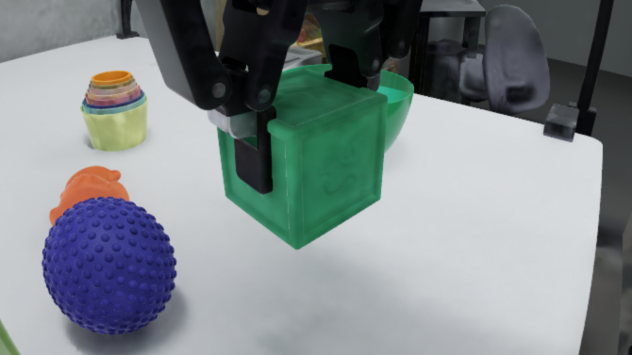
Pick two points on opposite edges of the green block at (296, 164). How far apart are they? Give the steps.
Actual size ≈ 8.1 cm
Endpoints: (242, 209), (382, 94)
Size in pixels = √((382 − 242)² + (209 − 94)²) = 181 px
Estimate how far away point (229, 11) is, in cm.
15.7
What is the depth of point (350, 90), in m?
0.192
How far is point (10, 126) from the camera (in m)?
0.516
